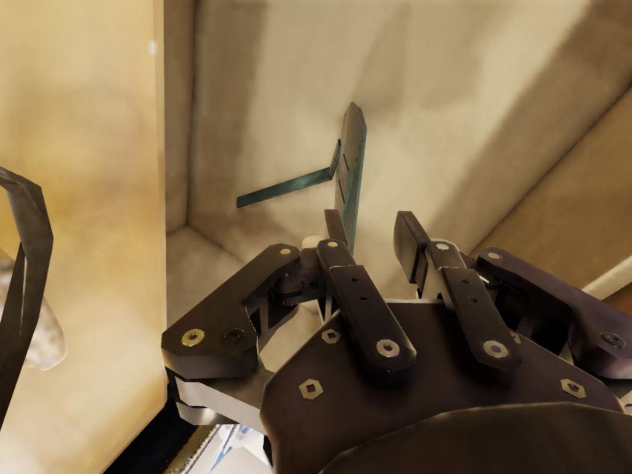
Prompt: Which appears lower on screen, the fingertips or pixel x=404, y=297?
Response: Pixel x=404, y=297.

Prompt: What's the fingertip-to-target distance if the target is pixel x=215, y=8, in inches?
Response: 13.0 inches.

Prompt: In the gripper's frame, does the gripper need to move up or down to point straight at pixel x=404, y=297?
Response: Down.

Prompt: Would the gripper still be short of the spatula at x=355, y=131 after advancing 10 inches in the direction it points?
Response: No.

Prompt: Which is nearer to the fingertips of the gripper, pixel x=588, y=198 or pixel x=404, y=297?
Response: Pixel x=588, y=198.

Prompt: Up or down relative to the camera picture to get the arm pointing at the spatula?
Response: Up.

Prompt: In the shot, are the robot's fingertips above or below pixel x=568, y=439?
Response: Above.

